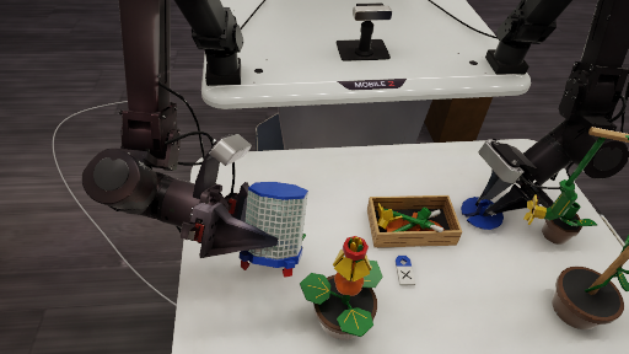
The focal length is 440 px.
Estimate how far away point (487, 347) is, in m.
0.604
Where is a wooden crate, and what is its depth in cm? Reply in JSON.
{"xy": [401, 239], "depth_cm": 70.0}
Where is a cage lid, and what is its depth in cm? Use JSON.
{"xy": [485, 224], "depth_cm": 74.6}
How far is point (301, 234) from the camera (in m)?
0.539
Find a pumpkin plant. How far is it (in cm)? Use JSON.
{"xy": [350, 318], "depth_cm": 54.7}
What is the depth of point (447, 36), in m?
1.047
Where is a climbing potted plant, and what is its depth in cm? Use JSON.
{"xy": [596, 295], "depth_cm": 61.1}
